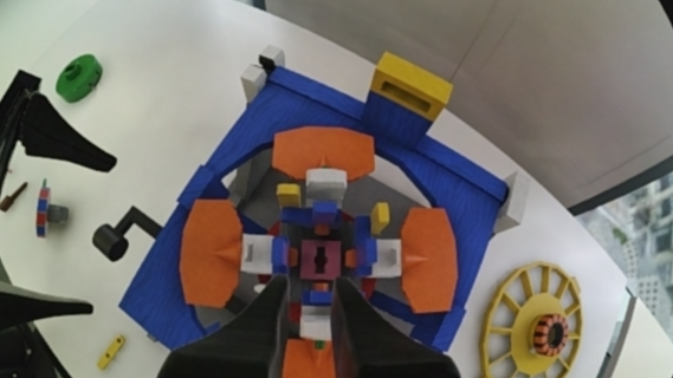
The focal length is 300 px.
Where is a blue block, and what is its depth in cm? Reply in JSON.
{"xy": [367, 253], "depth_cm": 16.6}
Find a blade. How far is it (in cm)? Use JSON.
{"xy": [206, 229], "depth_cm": 20.6}
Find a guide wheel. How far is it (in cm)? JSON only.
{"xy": [537, 354], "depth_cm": 30.6}
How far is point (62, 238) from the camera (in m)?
0.385
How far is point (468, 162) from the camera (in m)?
0.235
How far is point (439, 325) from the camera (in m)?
0.196
